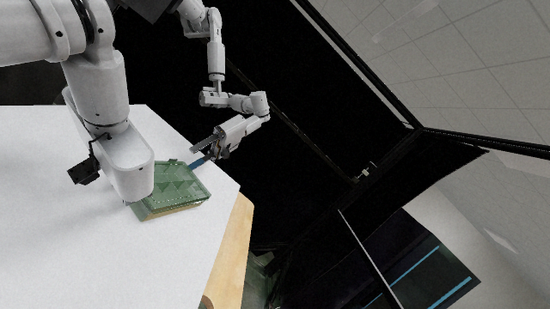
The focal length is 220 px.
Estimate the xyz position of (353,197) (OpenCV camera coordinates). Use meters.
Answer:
(0.569, 0.314, 1.564)

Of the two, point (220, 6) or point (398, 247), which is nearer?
point (398, 247)

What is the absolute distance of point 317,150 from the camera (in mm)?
1531

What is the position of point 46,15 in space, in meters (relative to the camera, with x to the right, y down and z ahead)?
(-0.156, -0.095, 0.148)

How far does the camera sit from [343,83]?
1.67 m

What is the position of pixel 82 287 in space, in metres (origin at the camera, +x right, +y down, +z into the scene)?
(-0.251, 0.173, 0.282)

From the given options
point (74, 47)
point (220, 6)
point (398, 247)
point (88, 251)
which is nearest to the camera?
point (74, 47)

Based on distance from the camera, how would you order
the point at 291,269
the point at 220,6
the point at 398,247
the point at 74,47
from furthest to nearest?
the point at 291,269 → the point at 220,6 → the point at 398,247 → the point at 74,47

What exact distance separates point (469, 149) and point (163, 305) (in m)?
1.58

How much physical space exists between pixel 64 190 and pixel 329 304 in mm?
1560

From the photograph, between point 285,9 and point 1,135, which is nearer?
point 1,135

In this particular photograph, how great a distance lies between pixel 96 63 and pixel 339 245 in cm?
160.0

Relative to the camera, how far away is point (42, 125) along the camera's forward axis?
42.5 centimetres

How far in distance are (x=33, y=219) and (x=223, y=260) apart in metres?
0.37

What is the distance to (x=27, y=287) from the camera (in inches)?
9.69

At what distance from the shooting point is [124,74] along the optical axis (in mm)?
235

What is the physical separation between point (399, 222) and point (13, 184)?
1595 mm

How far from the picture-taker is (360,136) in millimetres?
1732

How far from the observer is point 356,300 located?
1385mm

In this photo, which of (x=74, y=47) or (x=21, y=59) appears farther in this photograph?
(x=74, y=47)

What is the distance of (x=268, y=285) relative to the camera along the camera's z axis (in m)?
1.64

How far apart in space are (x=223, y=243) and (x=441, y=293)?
160.4 centimetres

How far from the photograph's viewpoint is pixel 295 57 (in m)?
1.60
